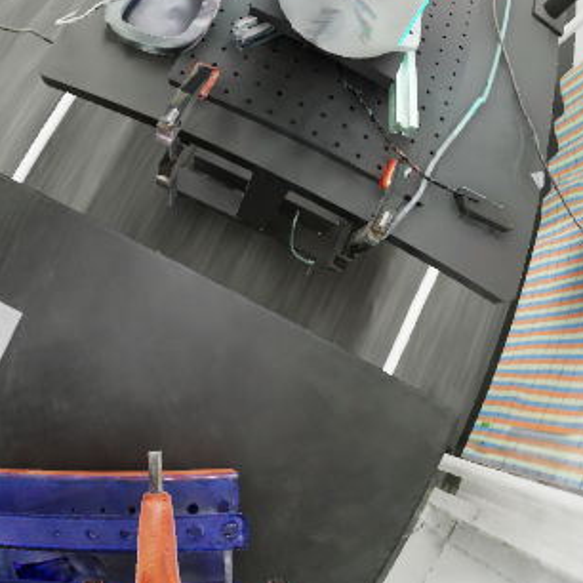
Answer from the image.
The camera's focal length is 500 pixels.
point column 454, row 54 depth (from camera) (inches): 22
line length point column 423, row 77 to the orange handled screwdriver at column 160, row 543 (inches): 22
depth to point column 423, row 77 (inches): 22
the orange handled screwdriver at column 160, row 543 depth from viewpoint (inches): 7
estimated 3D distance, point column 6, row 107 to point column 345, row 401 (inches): 56
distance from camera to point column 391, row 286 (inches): 58
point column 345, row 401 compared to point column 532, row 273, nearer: point column 345, row 401
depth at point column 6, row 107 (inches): 50
